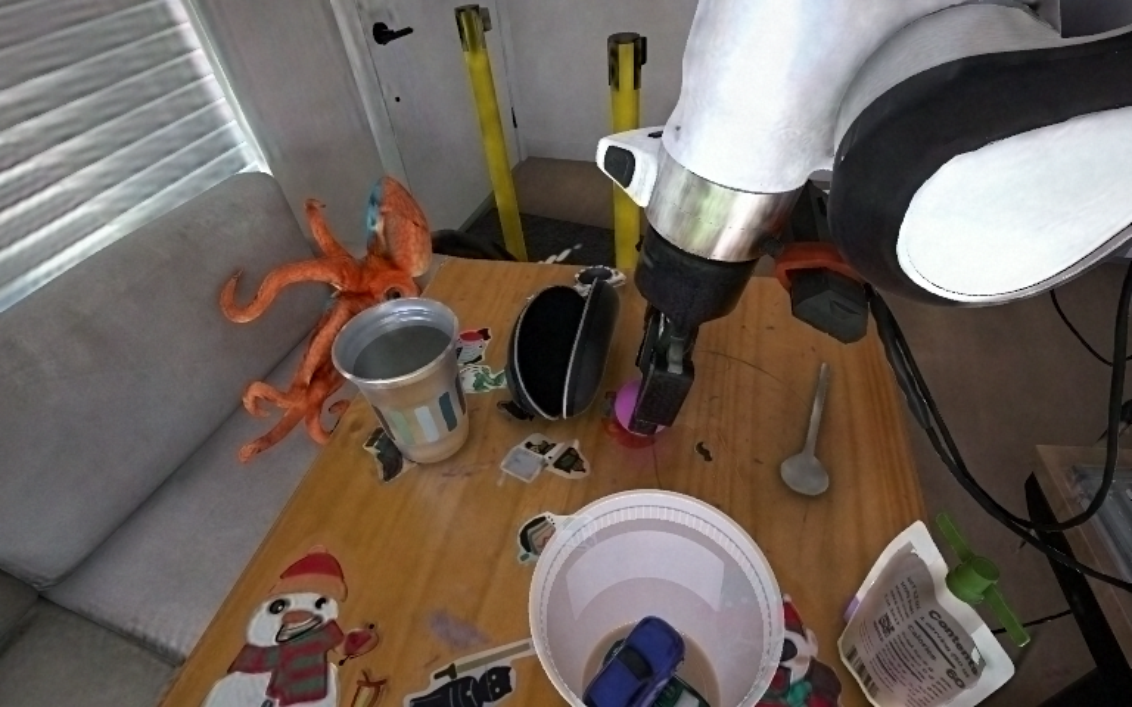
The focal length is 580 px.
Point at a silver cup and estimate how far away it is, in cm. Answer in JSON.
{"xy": [404, 388], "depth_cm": 43.1}
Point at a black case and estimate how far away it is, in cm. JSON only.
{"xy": [560, 355], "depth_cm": 59.0}
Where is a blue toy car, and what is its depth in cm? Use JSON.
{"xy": [652, 654], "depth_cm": 34.3}
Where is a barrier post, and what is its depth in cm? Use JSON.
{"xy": [622, 46], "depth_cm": 121.2}
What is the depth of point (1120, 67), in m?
0.177
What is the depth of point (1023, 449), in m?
1.542
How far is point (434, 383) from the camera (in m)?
0.446
